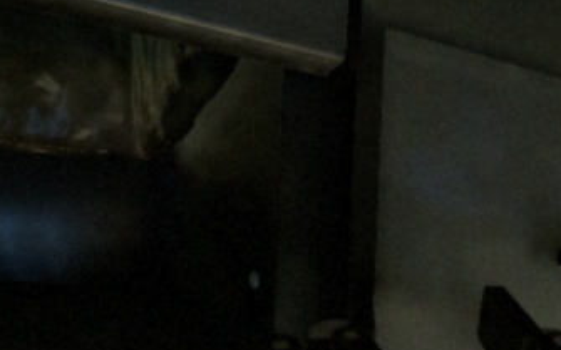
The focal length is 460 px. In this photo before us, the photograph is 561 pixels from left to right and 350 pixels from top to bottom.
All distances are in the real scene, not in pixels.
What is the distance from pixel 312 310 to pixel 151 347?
16.2cm

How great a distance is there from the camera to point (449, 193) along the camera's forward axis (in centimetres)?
17.3

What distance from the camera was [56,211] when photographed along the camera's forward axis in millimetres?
701

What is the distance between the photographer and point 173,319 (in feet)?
1.36

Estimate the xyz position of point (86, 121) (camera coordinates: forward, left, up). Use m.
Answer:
(0.542, 0.205, 0.050)

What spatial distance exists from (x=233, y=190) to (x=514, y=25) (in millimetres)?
168

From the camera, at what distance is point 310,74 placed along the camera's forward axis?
0.20 m

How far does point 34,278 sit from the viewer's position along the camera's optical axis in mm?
679

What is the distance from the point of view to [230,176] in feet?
0.92

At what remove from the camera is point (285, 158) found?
193 millimetres

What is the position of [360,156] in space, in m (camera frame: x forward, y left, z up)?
(0.178, -0.033, 0.006)

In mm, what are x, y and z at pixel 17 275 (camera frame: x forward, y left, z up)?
(673, 360, -149)

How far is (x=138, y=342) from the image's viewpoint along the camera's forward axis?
317 mm

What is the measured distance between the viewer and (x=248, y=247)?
228 mm
